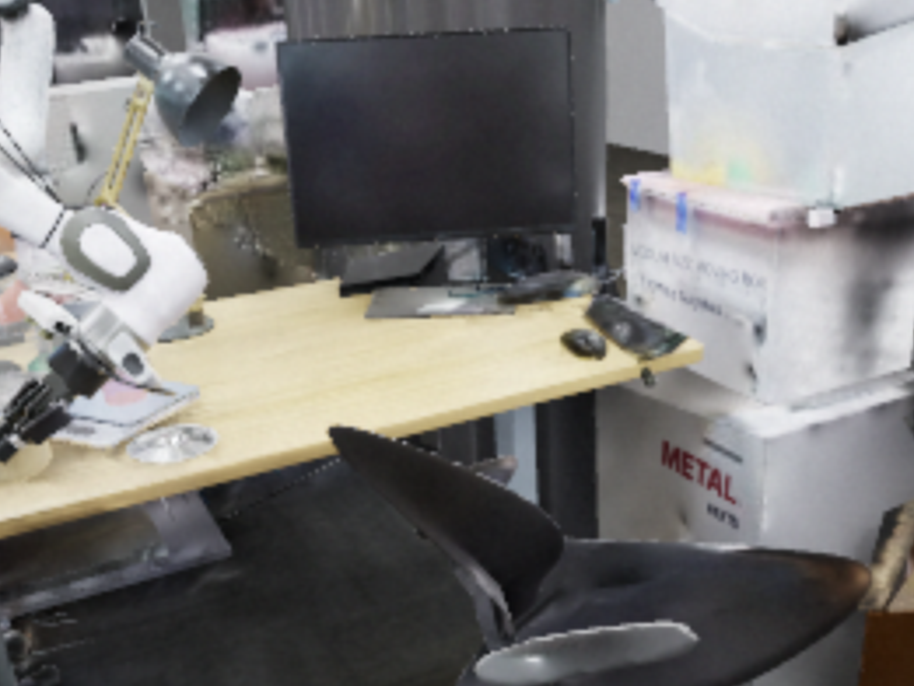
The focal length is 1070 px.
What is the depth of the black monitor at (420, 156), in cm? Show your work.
True size ~ 50.3 cm
Endpoints: (287, 163), (573, 149)
Size in the image = sqrt((573 - 287)**2 + (163 - 149)**2) = 286 px
Distance = focal length * true size / size in the image = 1070 * 50.3 / 286 = 188.2 cm
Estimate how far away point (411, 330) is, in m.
1.856
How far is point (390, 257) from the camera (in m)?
2.220
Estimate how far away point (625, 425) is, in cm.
207.4
